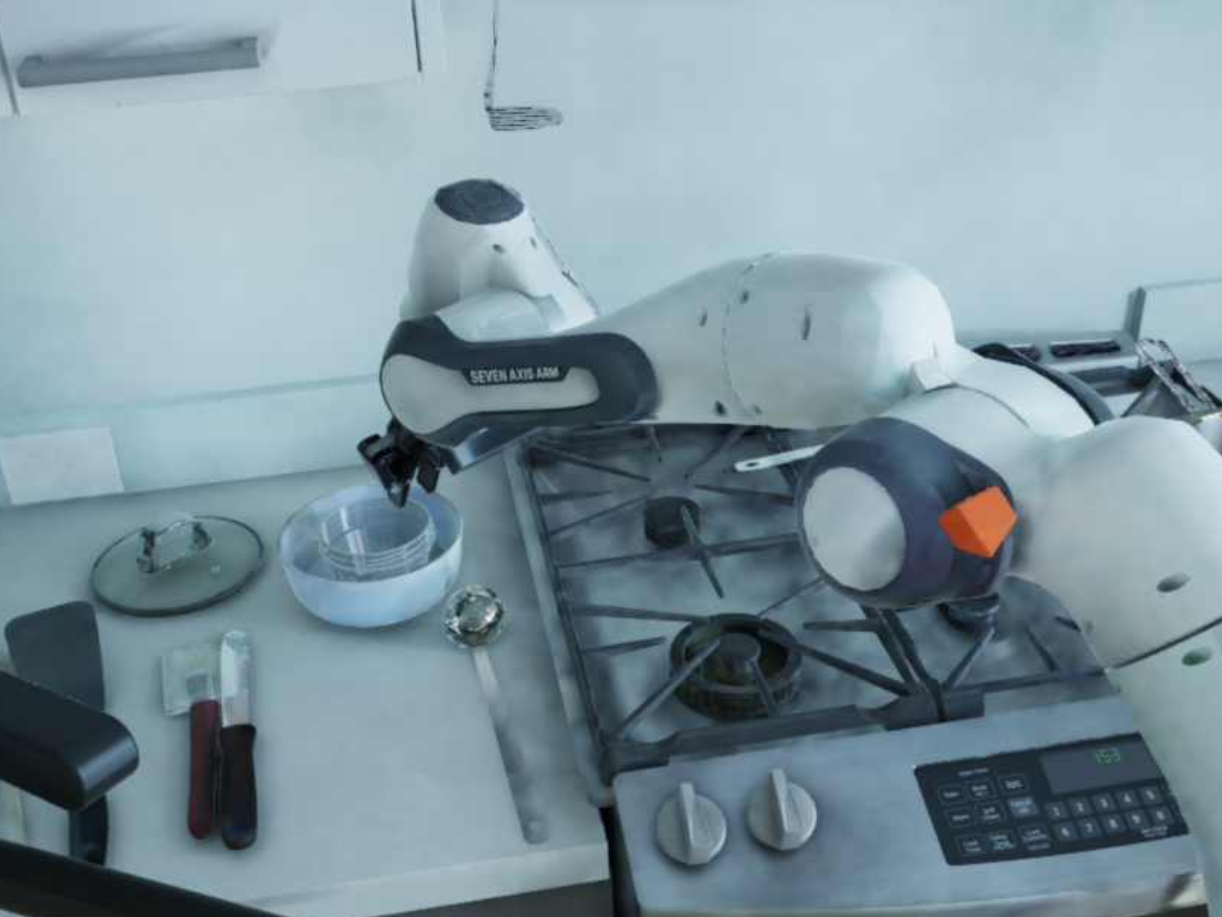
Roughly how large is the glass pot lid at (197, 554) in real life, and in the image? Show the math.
Physical size ≈ 17.3 cm
Endpoints: (107, 607), (248, 525)
Apparent size = sqrt((248 - 107)^2 + (607 - 525)^2) = 163 px
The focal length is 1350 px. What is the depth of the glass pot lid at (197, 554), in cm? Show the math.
Distance = focal length * physical size / apparent size = 1350 * 17.3 / 163 = 143.3 cm
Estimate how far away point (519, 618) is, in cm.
127.2
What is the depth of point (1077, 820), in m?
1.02
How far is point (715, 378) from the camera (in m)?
0.83
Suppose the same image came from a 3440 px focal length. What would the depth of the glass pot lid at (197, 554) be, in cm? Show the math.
Distance = focal length * physical size / apparent size = 3440 * 17.3 / 163 = 365.1 cm
